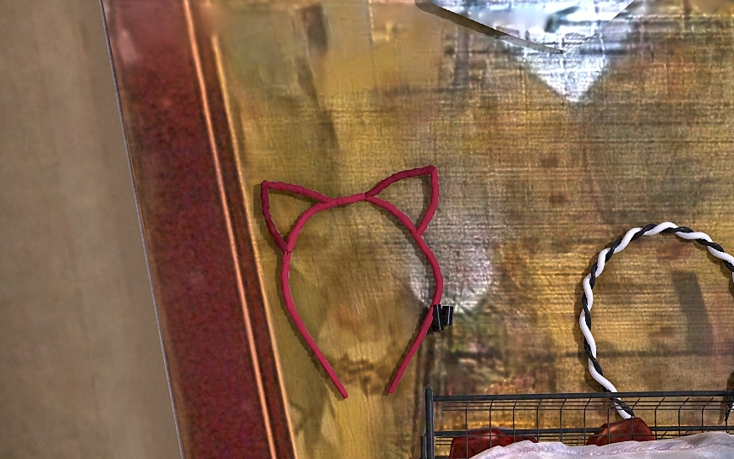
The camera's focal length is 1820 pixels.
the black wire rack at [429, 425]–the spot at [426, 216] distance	0.49 m
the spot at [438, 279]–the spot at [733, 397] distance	0.24 m
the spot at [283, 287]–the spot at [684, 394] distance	0.48 m
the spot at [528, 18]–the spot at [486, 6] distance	0.03 m
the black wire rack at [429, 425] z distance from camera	0.94 m
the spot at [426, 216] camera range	1.41 m
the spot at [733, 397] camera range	1.38 m
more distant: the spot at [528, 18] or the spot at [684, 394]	the spot at [528, 18]
